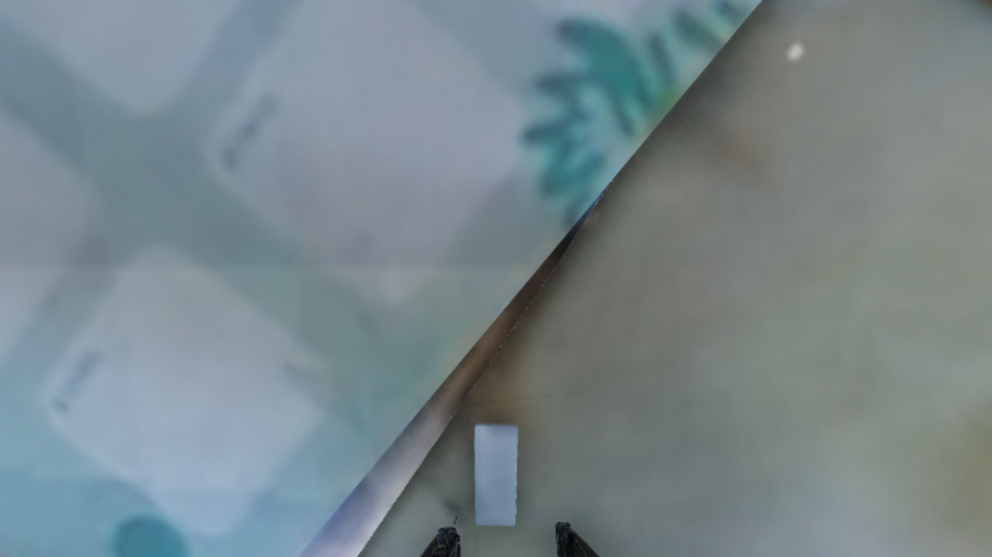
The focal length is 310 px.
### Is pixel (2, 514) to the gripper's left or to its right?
That's left.

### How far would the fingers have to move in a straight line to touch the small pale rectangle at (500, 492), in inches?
My estimate: 0.5 in.

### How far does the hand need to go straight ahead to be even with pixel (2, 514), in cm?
Around 0.5 cm to go.

